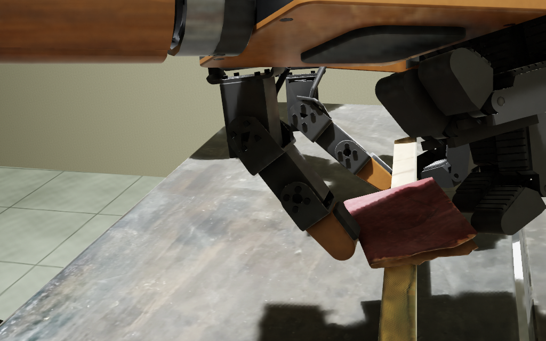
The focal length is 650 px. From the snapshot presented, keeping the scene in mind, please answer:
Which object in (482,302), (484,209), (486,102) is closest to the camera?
(486,102)

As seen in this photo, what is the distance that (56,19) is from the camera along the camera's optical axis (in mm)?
231

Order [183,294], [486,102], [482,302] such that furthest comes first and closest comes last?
[183,294]
[482,302]
[486,102]

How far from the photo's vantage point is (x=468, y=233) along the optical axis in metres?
0.35

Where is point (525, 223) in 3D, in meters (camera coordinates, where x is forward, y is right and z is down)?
(0.347, 0.134, 0.028)

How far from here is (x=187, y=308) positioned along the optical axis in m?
0.47

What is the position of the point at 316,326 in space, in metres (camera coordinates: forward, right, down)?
(0.440, 0.029, 0.105)

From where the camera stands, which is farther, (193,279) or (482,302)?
(193,279)

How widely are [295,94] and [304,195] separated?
0.542 feet

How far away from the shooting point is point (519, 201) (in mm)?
346

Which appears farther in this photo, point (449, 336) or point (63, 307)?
point (63, 307)

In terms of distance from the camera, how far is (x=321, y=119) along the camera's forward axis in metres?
0.51

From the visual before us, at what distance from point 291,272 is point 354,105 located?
463 mm

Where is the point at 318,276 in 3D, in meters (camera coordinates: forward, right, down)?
(0.501, 0.034, 0.081)

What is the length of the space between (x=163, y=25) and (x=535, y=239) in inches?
15.76

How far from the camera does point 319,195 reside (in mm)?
370

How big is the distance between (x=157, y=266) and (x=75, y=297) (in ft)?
0.23

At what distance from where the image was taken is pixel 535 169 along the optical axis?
350mm

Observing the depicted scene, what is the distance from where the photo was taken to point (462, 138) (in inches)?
11.60

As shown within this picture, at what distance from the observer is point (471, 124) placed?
0.940 feet

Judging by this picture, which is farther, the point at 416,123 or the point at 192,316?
the point at 192,316

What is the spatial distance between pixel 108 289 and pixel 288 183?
20.5cm

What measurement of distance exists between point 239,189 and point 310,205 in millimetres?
306
